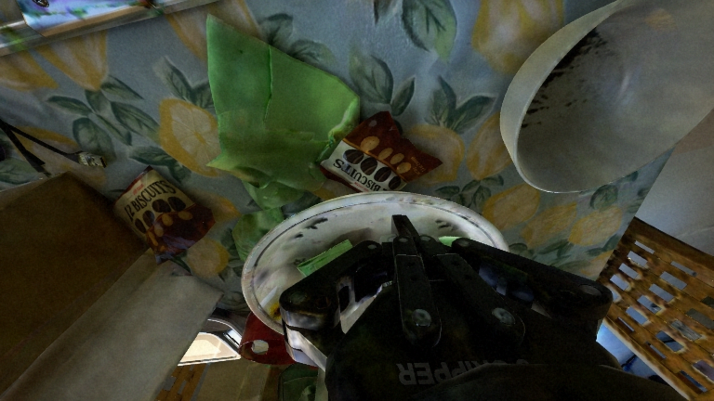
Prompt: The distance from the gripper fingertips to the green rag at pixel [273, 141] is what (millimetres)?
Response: 134mm

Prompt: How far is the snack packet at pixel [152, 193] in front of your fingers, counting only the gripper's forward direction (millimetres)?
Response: 83mm

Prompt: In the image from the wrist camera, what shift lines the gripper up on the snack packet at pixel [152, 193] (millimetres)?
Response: 253mm left, 3mm up

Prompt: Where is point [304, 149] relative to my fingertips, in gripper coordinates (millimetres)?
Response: 83mm left, 50mm up, 76mm forward

